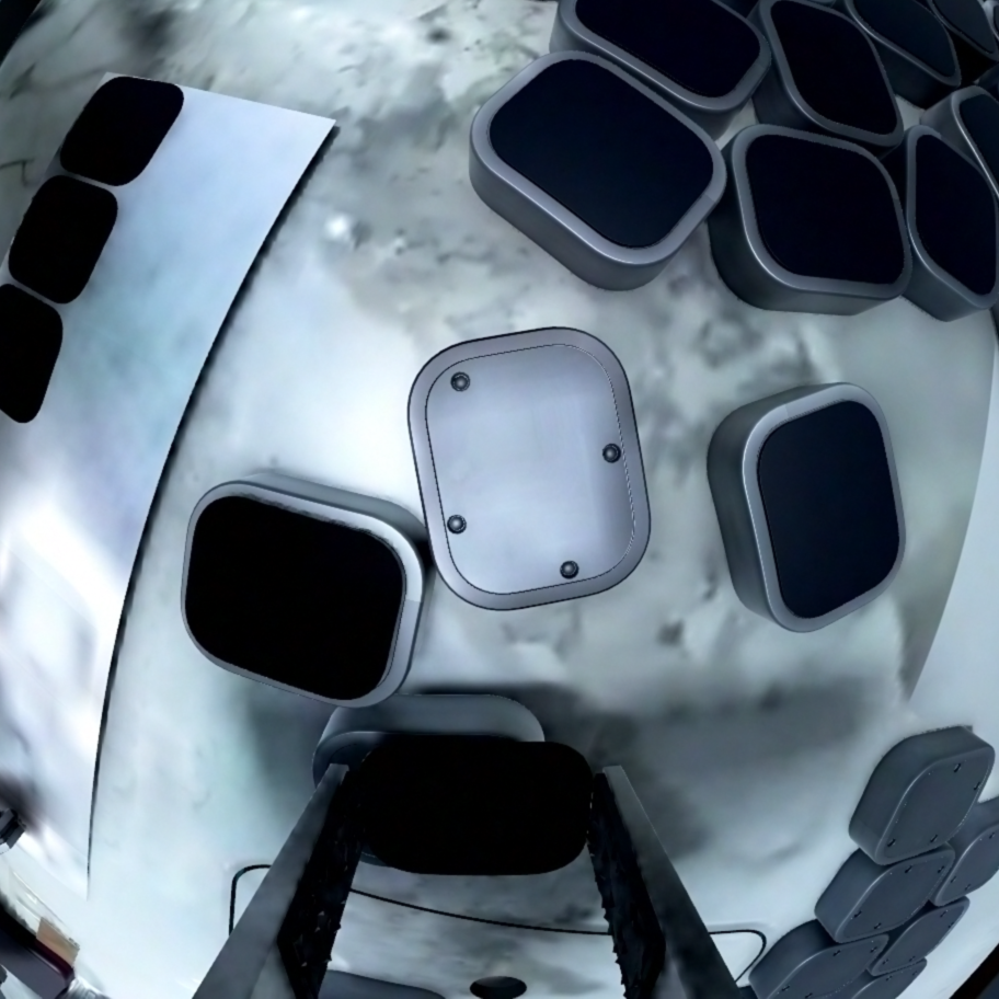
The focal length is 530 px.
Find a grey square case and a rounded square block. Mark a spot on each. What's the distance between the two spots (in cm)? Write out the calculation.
Grey square case: at (548, 472), depth ≈ 11.6 cm
Rounded square block: at (810, 509), depth ≈ 11.4 cm
Gap across the image ≈ 6.7 cm
Depth gap = 11.6 - 11.4 = 0.2 cm
Distance = sqrt(gap across the image^2 + depth gap^2) = sqrt(6.7^2 + 0.2^2) = 6.7 cm
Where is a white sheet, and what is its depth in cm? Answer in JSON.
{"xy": [24, 517], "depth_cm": 13.5}
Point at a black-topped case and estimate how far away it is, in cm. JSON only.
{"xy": [811, 215], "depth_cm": 11.4}
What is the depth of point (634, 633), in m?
0.136
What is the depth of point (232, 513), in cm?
11.1
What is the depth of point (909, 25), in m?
0.114
